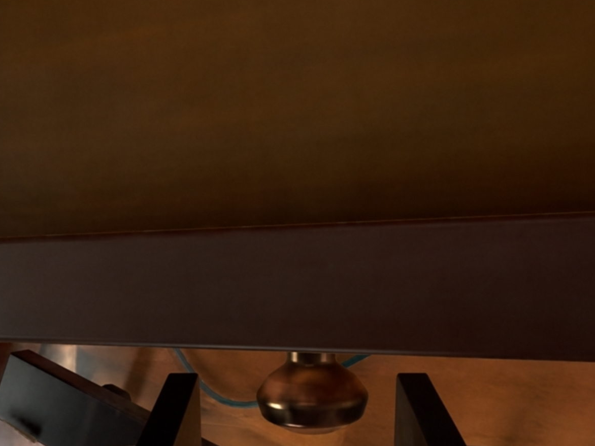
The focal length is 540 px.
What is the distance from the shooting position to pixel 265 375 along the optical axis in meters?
0.628

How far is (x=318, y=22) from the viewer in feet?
0.529

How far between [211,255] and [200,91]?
0.341ft

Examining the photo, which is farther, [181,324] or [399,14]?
[399,14]

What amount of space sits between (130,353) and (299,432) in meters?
0.617

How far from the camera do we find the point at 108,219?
178 mm

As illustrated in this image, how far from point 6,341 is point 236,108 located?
0.099 meters

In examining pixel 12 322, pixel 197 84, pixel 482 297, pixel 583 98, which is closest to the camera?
pixel 482 297

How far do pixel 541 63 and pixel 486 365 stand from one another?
474 mm

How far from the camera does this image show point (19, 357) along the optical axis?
1.939 ft

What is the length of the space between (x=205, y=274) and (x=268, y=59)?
0.103m

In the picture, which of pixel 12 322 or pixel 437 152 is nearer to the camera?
pixel 12 322

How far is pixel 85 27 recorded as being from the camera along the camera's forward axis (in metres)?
0.187

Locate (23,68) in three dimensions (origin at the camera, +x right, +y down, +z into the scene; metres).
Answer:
(-0.098, -0.055, 0.193)

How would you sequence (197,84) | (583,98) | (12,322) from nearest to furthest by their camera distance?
(12,322) < (583,98) < (197,84)

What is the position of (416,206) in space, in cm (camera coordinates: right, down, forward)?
(3.2, -0.5, 14.9)

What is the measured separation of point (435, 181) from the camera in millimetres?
148

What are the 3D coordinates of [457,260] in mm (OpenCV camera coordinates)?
(20, 5, 70)

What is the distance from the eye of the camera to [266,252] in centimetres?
7.7

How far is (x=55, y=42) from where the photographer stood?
0.624 feet

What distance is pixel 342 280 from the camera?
0.074 metres

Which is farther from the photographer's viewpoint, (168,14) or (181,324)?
(168,14)
